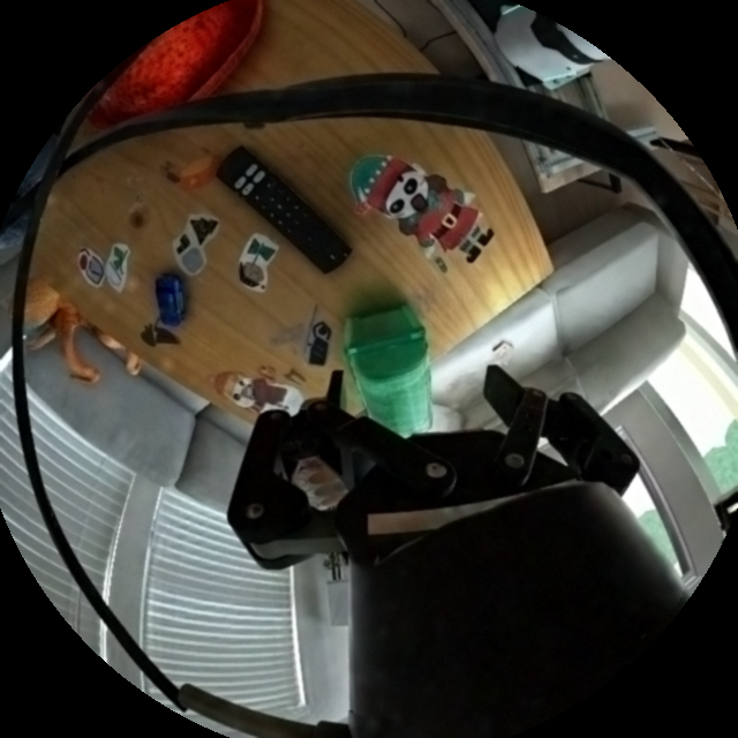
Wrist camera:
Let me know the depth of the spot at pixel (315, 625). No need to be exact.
About 1.12 metres from the camera.

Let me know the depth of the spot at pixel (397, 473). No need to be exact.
About 0.07 metres from the camera.

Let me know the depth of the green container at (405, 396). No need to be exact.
About 0.26 metres from the camera.

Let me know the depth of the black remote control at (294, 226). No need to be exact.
About 0.22 metres from the camera.

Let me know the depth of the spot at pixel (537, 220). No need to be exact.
About 1.10 metres from the camera.

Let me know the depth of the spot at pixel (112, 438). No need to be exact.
About 0.69 metres from the camera.

